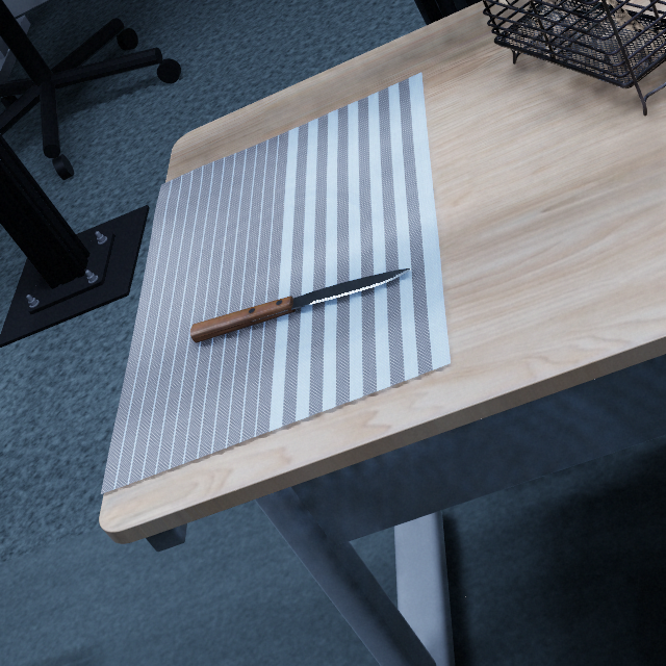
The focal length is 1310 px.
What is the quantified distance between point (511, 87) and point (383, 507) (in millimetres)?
415

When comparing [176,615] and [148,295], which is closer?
[148,295]

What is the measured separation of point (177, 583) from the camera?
1853 millimetres

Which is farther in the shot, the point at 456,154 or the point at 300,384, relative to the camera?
the point at 456,154

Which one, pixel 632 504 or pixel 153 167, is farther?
pixel 153 167

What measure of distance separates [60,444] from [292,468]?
1.377 meters

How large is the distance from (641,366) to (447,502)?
235mm

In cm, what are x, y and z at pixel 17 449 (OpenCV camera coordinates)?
(-55.7, 20.4, 230.9)

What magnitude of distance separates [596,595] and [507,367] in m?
0.666

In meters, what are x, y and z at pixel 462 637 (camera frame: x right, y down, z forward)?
(0.153, 0.359, 1.547)

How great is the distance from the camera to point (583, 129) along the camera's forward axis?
109.9 centimetres

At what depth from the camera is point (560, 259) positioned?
3.230 feet

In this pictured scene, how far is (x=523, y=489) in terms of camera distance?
1.675 metres

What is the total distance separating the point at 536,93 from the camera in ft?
3.860

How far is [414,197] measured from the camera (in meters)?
1.140

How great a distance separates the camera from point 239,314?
1.109 meters

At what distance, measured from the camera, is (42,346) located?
2540 millimetres
